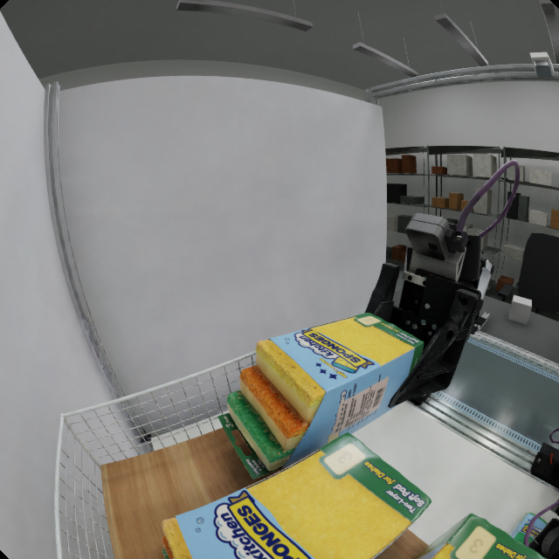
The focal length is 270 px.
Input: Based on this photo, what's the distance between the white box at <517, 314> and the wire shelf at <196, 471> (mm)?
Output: 1547 mm.
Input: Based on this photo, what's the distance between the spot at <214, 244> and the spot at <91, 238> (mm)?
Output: 301 mm.
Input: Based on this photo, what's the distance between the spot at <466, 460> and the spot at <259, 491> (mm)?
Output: 686 mm.
